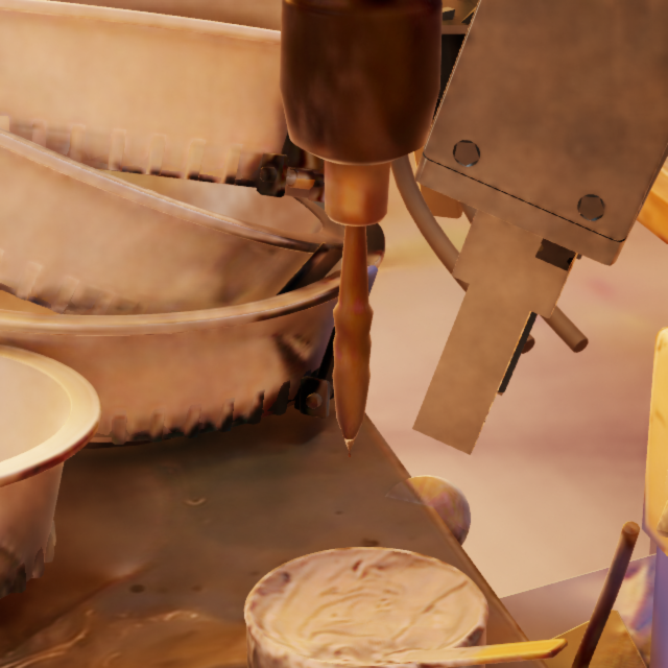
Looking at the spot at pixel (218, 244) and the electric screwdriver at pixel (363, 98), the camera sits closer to the electric screwdriver at pixel (363, 98).
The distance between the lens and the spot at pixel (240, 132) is 61.2 centimeters.
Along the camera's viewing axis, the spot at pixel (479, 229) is 50.3 centimeters out.
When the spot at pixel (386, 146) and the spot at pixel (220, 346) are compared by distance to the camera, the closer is the spot at pixel (386, 146).
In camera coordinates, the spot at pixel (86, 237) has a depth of 61.2 centimeters.
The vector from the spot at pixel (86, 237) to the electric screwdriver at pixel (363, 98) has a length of 27.4 centimeters.
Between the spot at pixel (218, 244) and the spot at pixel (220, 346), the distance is 3.0 centimeters.
